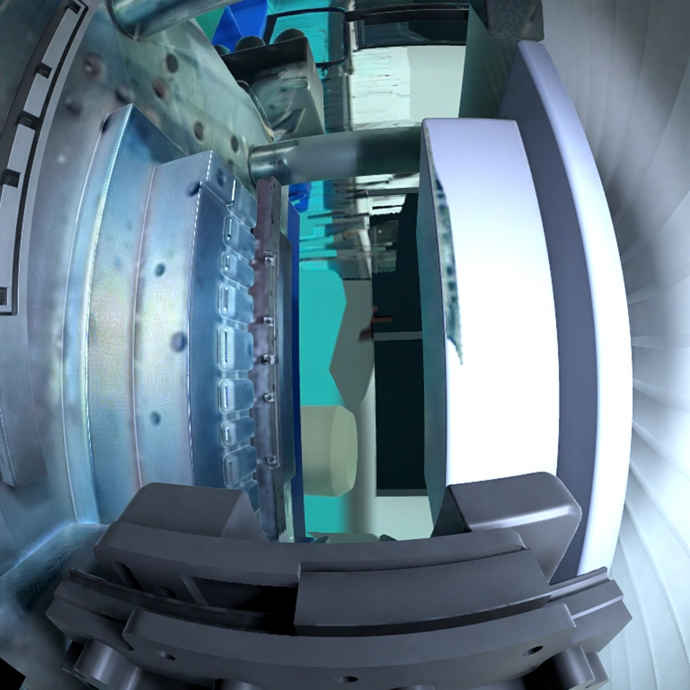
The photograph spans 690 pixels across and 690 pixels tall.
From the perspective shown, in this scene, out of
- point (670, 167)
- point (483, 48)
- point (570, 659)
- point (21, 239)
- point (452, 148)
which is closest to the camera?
point (570, 659)

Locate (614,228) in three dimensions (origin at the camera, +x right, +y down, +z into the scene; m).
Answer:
(0.077, -0.033, 0.075)

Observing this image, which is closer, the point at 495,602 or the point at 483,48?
the point at 495,602

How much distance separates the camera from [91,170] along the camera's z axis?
11.1 centimetres

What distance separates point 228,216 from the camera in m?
0.153

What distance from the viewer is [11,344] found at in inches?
2.61

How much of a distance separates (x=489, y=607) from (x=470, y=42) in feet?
0.954

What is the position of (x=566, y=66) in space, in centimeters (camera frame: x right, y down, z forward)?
(7.4, -9.4, 7.4)

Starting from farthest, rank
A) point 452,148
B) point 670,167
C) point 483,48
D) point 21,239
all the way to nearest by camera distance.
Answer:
point 483,48 > point 452,148 > point 21,239 > point 670,167

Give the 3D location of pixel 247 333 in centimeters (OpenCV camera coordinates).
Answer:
(-4.9, -0.6, 17.0)

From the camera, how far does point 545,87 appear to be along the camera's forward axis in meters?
0.081

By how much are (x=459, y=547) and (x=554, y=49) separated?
0.149 m

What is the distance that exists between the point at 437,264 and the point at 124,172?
13.4cm

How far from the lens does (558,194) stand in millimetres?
90

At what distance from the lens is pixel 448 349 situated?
0.108 metres

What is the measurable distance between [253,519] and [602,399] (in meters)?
0.087

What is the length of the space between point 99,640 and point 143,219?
0.155 metres

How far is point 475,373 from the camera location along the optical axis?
105 mm

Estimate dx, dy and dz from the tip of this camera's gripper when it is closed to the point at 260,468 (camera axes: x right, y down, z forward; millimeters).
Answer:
(-51, -23, 38)

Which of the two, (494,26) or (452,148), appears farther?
(452,148)

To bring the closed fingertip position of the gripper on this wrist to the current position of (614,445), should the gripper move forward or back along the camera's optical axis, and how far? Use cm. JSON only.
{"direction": "back", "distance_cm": 7.1}

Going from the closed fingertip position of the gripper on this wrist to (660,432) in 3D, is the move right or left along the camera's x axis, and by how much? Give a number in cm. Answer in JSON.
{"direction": "right", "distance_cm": 7.1}

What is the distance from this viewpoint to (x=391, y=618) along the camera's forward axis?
0.094 ft

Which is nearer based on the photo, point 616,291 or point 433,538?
point 433,538

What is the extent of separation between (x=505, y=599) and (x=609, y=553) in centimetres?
7.9

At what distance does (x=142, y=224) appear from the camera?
132 mm

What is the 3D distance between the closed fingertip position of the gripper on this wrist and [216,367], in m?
0.101
